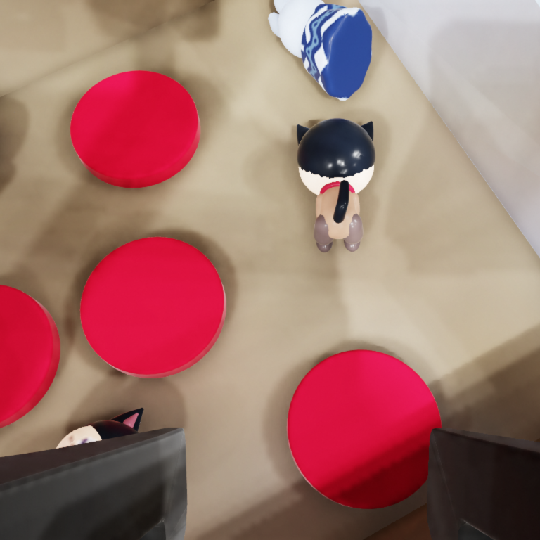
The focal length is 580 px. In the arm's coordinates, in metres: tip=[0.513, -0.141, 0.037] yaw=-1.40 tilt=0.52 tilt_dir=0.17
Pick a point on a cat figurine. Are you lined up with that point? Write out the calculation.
Cat figurine: at (323, 151)
Going straight down, the gripper lands at: (295, 476)
Error right in the image ≈ 0.008 m
Error up in the image ≈ 0.096 m
Image right, in the arm's axes = (cos(yaw), sin(yaw)) = (cos(-1.40), sin(-1.40)) = (0.170, -0.985)
Image up, in the arm's axes = (-sin(yaw), cos(yaw)) = (0.985, 0.170)
Move = error right * image right + error up * image up = 0.008 * (0.170, -0.985) + 0.096 * (0.985, 0.170) = (0.096, 0.008) m
Goal = tip + move = (0.513, -0.141) + (0.096, 0.008) = (0.609, -0.133) m
Distance to move = sqrt(0.096^2 + 0.008^2) = 0.096 m
Lined up (within 0.02 m)? 0.096 >= 0.02, so no
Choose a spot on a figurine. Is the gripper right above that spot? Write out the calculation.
Figurine: at (306, 27)
Going straight down, the gripper lands at: (295, 476)
Error right in the image ≈ 0.004 m
Error up in the image ≈ 0.147 m
Image right, in the arm's axes = (cos(yaw), sin(yaw)) = (cos(-1.40), sin(-1.40)) = (0.170, -0.985)
Image up, in the arm's axes = (-sin(yaw), cos(yaw)) = (0.985, 0.170)
Move = error right * image right + error up * image up = 0.004 * (0.170, -0.985) + 0.147 * (0.985, 0.170) = (0.145, 0.021) m
Goal = tip + move = (0.513, -0.141) + (0.145, 0.021) = (0.658, -0.120) m
Distance to move = sqrt(0.145^2 + 0.021^2) = 0.147 m
Lined up (within 0.02 m)? 0.147 >= 0.02, so no
